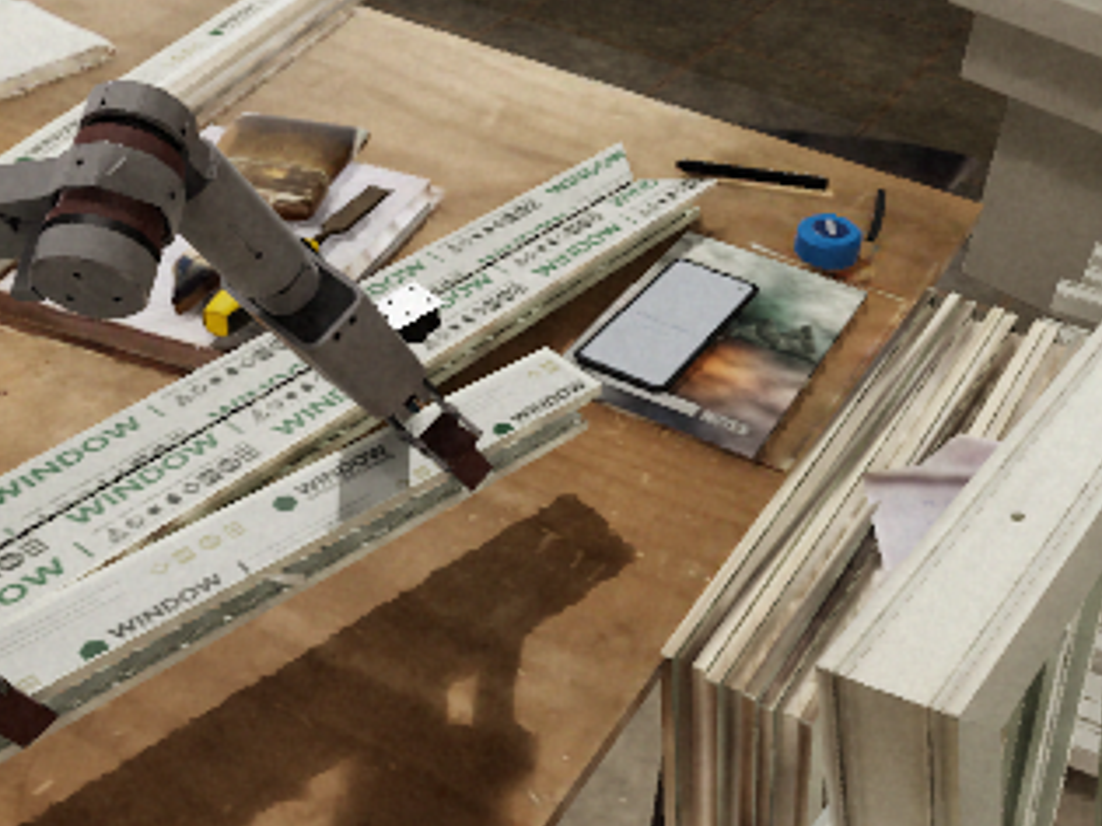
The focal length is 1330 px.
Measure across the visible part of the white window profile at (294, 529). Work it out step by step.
Real span ≈ 6.4 cm
Edge pixels: (269, 485), (323, 580)
Span in pixels = √((323 − 269)² + (580 − 485)²) = 109 px
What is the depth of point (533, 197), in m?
1.171
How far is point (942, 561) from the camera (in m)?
0.596
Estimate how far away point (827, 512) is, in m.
0.940
